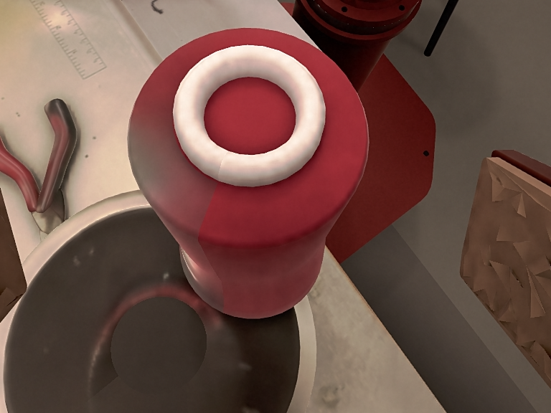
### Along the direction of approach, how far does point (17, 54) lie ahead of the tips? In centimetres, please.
29.5 centimetres

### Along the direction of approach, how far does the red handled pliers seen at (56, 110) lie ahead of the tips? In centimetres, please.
25.4 centimetres

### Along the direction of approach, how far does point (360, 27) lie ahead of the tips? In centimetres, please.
40.9 centimetres

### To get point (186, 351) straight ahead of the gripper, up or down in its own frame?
down

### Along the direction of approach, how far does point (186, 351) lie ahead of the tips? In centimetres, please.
6.5 centimetres

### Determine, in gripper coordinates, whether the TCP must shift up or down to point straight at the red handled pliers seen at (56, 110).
down

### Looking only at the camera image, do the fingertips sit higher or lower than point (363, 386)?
higher

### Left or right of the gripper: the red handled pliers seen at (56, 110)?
left

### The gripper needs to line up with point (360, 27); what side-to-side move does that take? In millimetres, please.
right by 115 millimetres

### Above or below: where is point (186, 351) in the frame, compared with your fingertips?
below

